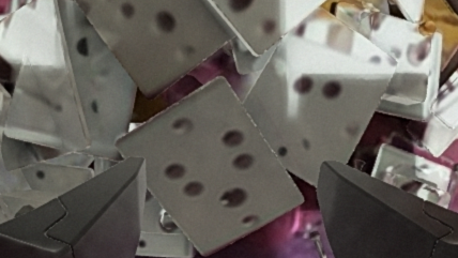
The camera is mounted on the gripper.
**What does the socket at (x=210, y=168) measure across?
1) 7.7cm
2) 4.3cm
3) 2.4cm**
2

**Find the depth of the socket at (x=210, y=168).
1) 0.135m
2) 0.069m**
1

